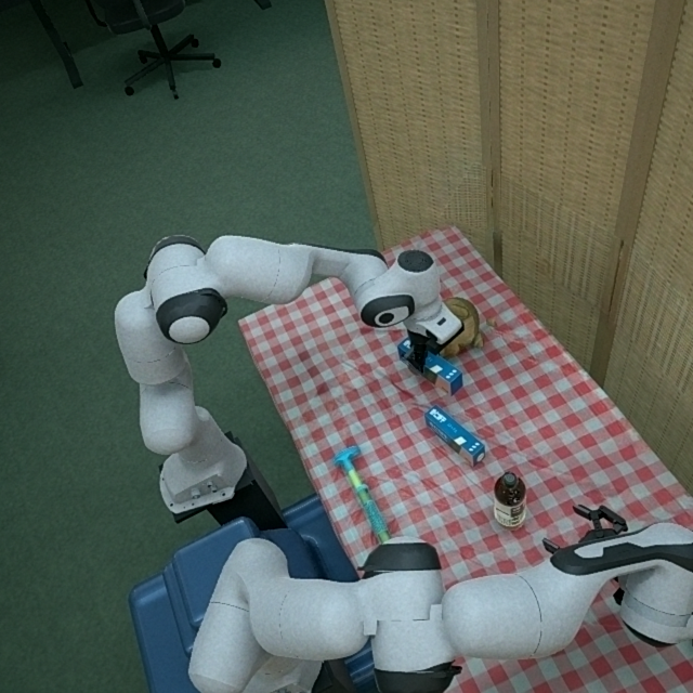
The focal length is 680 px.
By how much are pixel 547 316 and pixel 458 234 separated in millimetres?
384

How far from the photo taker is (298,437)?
67.78 inches

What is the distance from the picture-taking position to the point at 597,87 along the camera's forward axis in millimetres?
1412

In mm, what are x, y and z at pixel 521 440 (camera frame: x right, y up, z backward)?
(415, -222, -1602)

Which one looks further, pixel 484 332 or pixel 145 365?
pixel 484 332

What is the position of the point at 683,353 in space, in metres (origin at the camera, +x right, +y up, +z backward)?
(0.803, -0.017, -1.609)

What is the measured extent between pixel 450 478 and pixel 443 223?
0.907 m

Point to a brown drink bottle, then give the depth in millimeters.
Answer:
[508, 515], 1406 millimeters

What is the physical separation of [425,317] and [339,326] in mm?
556

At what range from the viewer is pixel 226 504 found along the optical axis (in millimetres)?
1703

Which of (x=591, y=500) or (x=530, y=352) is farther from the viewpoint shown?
(x=530, y=352)

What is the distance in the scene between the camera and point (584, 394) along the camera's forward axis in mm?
1642

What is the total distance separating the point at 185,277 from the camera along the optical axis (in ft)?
3.788

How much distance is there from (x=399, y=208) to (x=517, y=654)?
1.616 meters

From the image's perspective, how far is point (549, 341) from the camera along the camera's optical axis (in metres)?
1.752

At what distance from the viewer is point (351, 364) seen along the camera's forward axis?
5.997 ft

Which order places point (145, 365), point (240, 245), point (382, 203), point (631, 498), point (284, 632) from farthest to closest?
point (382, 203) > point (631, 498) > point (145, 365) > point (240, 245) > point (284, 632)

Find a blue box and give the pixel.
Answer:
(468, 444)

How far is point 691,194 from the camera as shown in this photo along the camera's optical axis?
52.93 inches
